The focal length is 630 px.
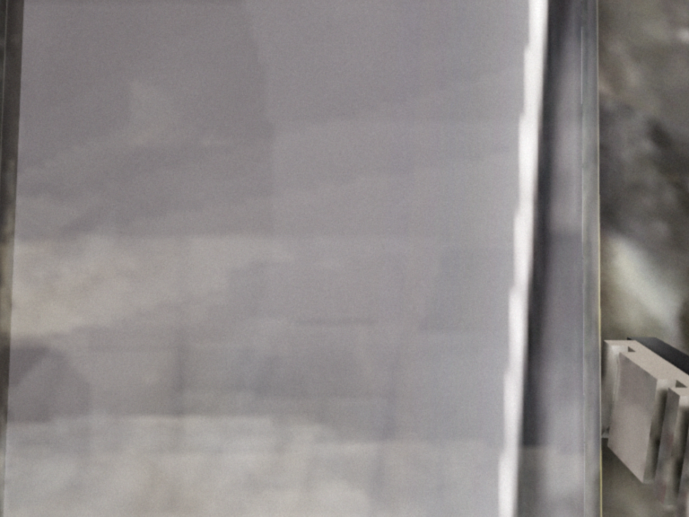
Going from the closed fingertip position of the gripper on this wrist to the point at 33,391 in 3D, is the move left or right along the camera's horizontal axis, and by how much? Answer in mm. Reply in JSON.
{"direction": "left", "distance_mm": 31}

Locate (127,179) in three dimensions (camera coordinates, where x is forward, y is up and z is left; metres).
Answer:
(0.073, 0.009, 0.026)

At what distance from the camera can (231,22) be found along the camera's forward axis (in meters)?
0.07

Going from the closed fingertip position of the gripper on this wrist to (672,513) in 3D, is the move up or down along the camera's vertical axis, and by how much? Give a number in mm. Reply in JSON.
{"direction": "down", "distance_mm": 22}

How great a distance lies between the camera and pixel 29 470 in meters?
0.07

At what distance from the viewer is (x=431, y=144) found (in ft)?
0.25

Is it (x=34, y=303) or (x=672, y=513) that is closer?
(x=34, y=303)

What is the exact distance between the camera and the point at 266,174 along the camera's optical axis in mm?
75

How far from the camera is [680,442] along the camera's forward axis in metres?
0.06

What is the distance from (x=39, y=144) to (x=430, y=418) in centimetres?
5.7

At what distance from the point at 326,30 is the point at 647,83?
5.3cm

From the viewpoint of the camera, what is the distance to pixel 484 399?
7.5cm

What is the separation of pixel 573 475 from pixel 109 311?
5.8 centimetres

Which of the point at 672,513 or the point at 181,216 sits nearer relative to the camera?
the point at 181,216

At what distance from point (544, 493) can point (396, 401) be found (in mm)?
21

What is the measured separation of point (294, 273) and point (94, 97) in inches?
1.25

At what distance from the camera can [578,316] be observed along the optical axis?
0.252ft

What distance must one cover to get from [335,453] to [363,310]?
0.056 ft

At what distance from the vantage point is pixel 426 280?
0.08m

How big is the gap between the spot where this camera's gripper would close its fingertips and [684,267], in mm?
61

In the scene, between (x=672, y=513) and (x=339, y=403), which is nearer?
(x=339, y=403)

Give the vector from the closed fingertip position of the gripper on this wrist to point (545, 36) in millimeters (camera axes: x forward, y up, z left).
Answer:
(0, 42, -30)

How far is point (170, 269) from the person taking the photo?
0.240 ft

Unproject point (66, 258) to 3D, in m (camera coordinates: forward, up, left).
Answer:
(0.072, 0.000, 0.033)

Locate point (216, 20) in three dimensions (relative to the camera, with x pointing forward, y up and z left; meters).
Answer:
(0.075, 0.029, 0.015)
